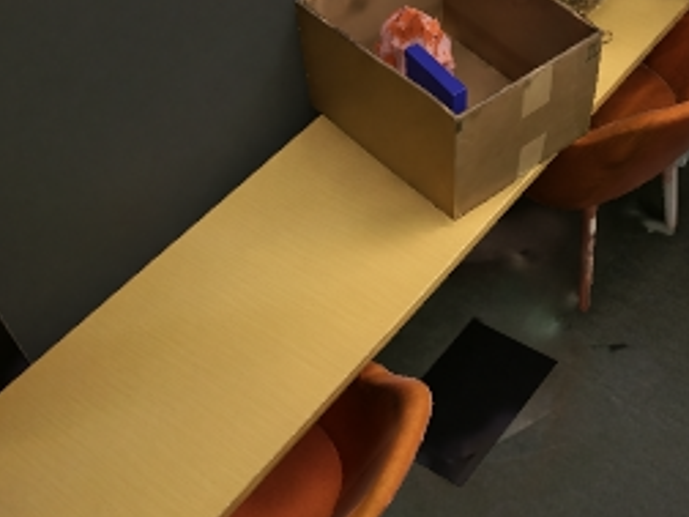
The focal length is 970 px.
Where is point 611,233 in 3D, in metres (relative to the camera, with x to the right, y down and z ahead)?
(0.770, -0.072, 2.735)

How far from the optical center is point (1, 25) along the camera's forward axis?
1410 millimetres

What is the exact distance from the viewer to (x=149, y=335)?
173.0cm

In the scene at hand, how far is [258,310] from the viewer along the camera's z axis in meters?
1.741

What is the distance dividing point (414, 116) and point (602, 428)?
1.037 m

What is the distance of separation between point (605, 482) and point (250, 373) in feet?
3.403

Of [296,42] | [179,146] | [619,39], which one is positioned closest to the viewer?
[179,146]

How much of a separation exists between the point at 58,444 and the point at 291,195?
633 millimetres

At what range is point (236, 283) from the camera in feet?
5.860

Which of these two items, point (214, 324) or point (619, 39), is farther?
point (619, 39)

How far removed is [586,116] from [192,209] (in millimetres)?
798

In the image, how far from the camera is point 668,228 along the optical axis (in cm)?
272.2

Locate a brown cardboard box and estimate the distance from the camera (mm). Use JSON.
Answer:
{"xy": [509, 113], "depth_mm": 1715}

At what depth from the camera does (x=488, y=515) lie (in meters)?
2.230

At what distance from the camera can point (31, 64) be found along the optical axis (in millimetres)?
1479

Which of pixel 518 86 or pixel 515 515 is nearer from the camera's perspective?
pixel 518 86

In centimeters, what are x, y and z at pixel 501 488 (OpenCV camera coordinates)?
(37.5, 54.9, 227.0)

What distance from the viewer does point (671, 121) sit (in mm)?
1920
